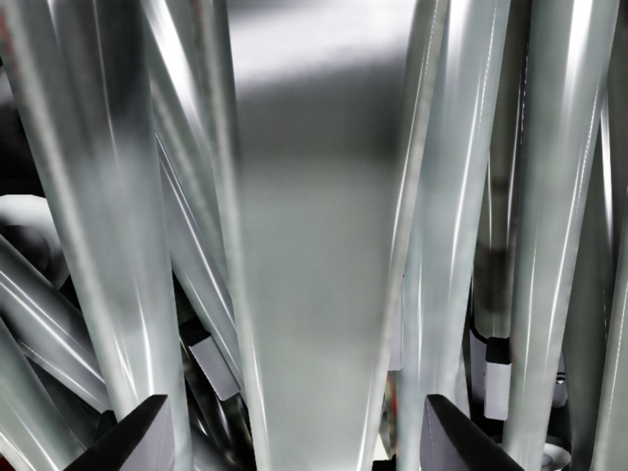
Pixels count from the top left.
**Question:** Which of these is closer to the viewer: the surface at (159, 200) or the surface at (531, 456)?
**Answer:** surface at (159, 200)

**Question:** Give me the direct distance from the surface at (531, 456) to the surface at (150, 308). Report lengths in cm. Roughly is fine.
**Answer:** 21

**Question:** I'm checking: the surface at (574, 284) further than 10 centimetres from the camera? Return a boolean.
**Answer:** true

**Question:** Depth to the surface at (150, 308), please. Report lengths in cm. Roughly is fine.
**Answer:** 12

**Question:** Which of the surface at (374, 140) and the surface at (625, 369) is at the front, depth-wise?
**Answer:** surface at (374, 140)

**Question:** Can you tell how far the surface at (285, 255) is from the camera? Report lengths in cm. Roughly is fine.
**Answer:** 10

**Question:** how far away is the surface at (374, 140) from the surface at (625, 369)
Report lengths in cm. Roughly is fine.
**Answer:** 17

